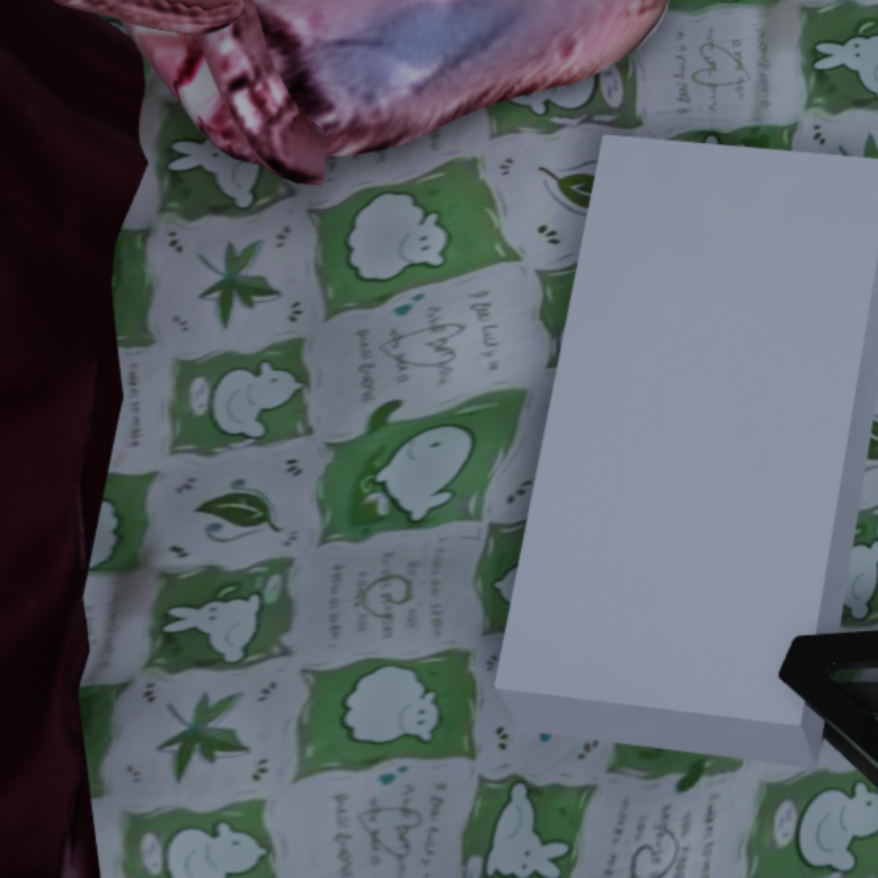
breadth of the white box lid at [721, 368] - 4.0 inches
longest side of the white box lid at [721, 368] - 7.6 inches
